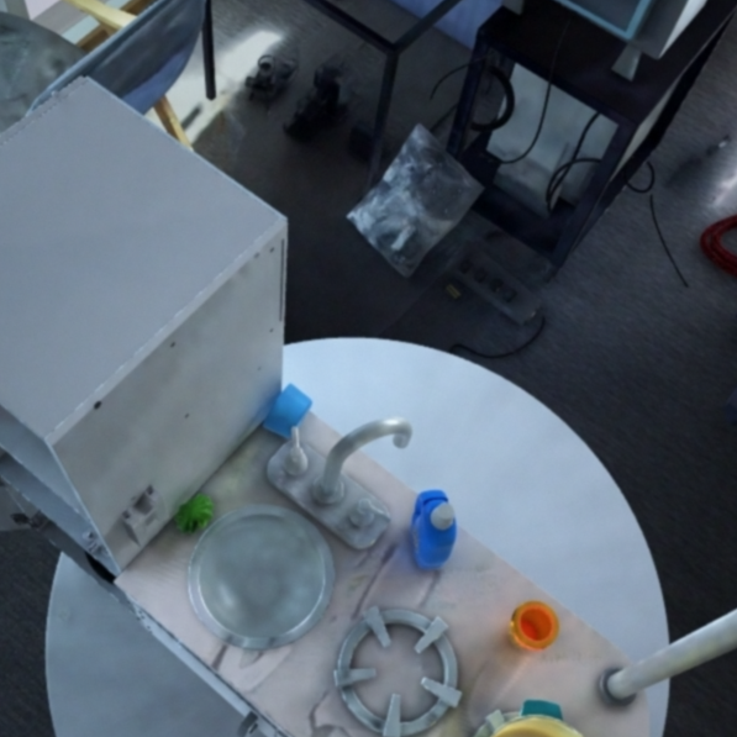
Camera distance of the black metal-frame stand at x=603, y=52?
about 2141 mm
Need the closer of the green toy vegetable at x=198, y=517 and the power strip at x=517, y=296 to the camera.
the green toy vegetable
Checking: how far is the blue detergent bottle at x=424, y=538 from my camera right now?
about 993 mm
